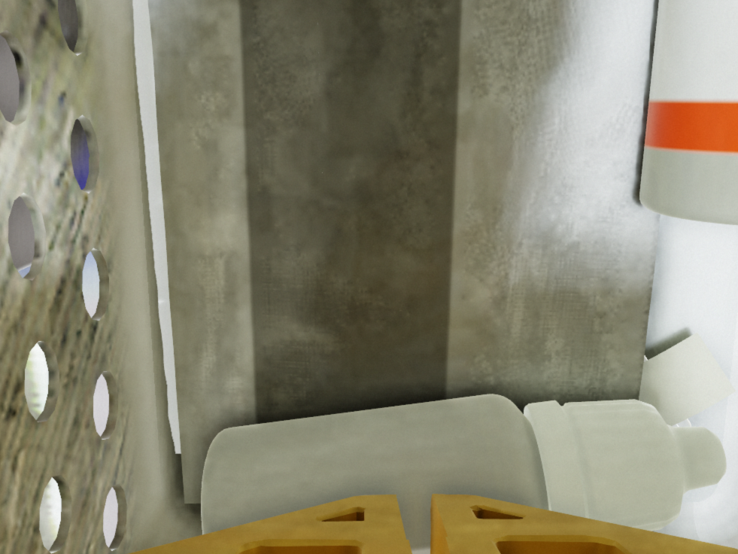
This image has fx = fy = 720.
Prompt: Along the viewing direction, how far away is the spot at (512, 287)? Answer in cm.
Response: 10 cm.

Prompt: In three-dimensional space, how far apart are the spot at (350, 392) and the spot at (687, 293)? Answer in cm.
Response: 6 cm.

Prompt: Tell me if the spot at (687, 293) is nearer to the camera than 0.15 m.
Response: Yes.

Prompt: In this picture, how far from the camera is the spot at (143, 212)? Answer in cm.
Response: 11 cm.

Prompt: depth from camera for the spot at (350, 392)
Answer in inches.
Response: 4 in.

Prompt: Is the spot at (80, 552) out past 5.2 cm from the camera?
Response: Yes.

